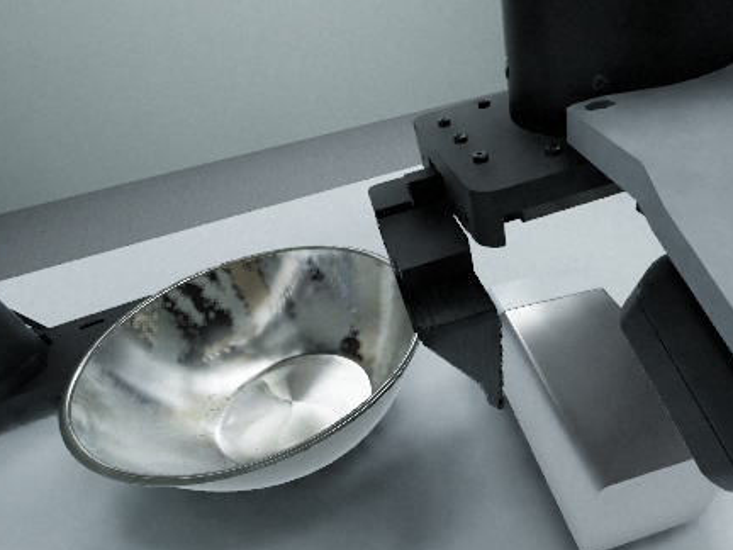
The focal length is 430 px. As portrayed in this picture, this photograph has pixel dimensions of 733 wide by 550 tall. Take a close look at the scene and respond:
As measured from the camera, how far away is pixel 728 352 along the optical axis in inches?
1.95

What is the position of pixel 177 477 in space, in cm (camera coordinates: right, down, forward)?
(-6.5, 7.8, 16.6)

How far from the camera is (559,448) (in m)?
0.15

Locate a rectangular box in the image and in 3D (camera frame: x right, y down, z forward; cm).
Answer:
(523, 297), at (8.3, 1.5, 20.7)

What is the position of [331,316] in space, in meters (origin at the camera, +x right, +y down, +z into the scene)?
(-0.016, 0.035, 0.303)

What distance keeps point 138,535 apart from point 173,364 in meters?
0.09

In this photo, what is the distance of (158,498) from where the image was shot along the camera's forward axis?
23.4 centimetres

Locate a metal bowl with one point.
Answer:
[270, 398]

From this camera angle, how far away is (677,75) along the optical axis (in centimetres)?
8.2

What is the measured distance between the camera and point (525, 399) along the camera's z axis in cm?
18.5

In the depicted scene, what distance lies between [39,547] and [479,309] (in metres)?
0.25

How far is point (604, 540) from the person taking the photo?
138 mm

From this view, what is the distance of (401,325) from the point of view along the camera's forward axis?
0.833 ft

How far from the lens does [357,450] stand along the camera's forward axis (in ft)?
0.74
